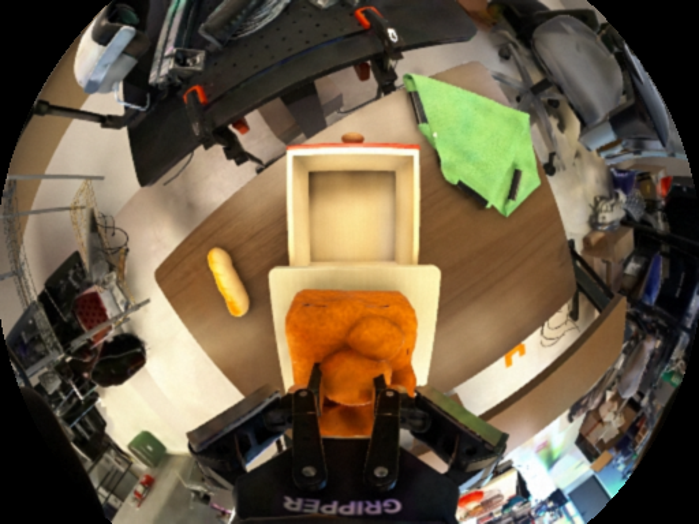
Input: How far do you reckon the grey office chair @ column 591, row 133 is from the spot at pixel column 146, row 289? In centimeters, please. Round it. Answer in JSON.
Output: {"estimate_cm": 212}
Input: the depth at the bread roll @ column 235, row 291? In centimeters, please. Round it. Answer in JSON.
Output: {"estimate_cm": 30}
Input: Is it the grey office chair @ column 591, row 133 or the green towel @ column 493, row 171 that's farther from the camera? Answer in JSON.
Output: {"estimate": "grey office chair"}
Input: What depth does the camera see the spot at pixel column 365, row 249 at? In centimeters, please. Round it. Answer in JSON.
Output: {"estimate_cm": 29}
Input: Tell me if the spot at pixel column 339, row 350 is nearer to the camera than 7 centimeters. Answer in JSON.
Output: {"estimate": false}
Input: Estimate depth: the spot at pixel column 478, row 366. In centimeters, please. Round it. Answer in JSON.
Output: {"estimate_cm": 35}
